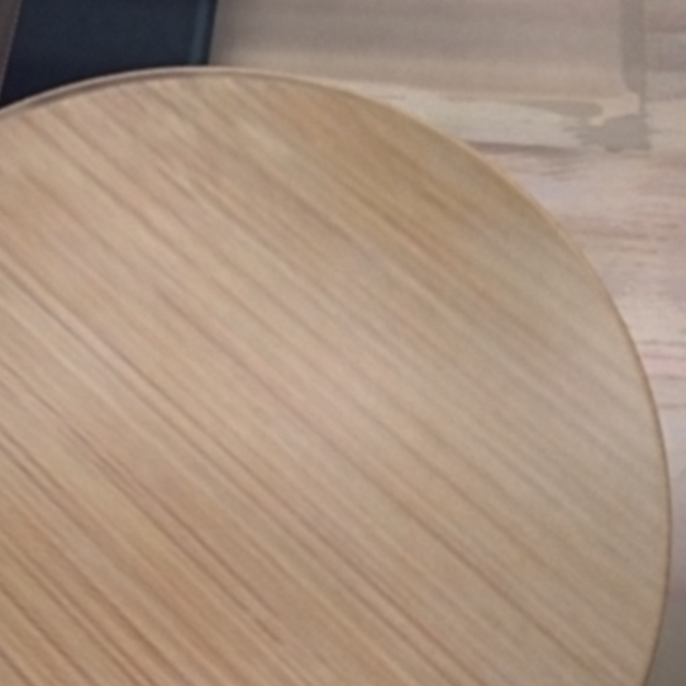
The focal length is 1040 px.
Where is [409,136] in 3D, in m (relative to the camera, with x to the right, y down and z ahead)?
(0.005, -0.016, 0.082)

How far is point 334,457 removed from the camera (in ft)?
0.24

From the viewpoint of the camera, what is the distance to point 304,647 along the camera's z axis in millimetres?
67

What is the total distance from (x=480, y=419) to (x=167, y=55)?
212 millimetres

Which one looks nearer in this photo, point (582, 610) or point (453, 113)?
point (582, 610)

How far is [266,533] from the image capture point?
7.0 centimetres

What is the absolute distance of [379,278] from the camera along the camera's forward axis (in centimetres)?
7.7

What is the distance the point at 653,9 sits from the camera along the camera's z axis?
284 millimetres

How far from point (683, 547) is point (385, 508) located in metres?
0.18

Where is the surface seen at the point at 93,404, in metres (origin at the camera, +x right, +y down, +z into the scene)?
(-0.018, 0.004, 0.073)

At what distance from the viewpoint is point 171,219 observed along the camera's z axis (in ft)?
0.26

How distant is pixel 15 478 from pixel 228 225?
0.080 ft

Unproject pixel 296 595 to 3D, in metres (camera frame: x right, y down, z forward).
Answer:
(-0.003, 0.017, 0.068)

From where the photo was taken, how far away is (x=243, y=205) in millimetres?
80

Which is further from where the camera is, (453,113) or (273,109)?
(453,113)

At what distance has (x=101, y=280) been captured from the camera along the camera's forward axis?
0.253 ft

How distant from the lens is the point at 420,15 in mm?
283

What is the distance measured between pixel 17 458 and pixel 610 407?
0.04 meters

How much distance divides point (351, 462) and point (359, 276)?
1.4 cm

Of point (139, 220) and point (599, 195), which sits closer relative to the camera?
point (139, 220)
